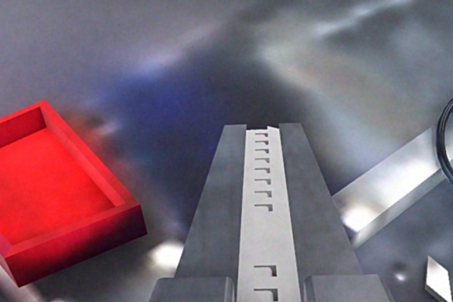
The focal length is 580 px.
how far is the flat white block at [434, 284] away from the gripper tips approx. 33.8 cm
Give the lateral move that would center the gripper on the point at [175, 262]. 5.8 cm left
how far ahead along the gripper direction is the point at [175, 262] approx. 28.5 cm
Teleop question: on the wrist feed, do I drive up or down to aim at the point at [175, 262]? down
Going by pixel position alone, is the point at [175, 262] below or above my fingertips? below
